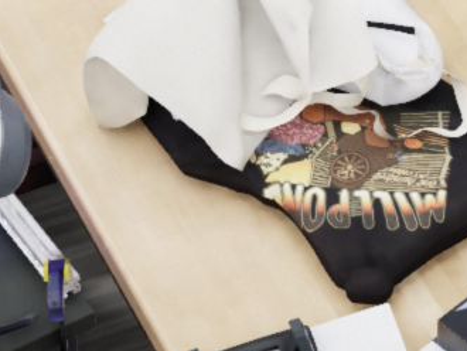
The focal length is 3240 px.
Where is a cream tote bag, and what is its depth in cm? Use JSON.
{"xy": [242, 91], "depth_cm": 355.7}
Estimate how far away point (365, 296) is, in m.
3.48
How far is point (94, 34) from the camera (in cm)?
377.7
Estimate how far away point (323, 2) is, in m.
3.57
